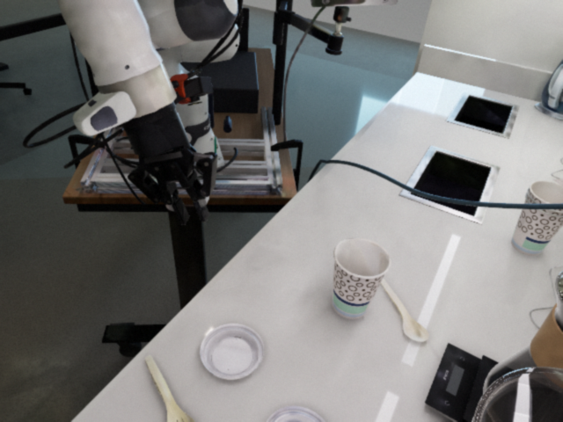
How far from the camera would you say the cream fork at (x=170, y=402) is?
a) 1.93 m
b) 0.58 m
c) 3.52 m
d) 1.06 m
b)
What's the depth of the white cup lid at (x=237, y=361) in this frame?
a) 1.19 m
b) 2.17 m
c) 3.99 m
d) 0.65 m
d)
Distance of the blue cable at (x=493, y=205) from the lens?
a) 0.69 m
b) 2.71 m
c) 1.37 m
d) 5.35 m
a)
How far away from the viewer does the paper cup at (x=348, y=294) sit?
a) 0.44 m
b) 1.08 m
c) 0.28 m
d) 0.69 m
d)
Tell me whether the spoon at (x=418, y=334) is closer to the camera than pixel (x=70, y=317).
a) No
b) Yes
b)
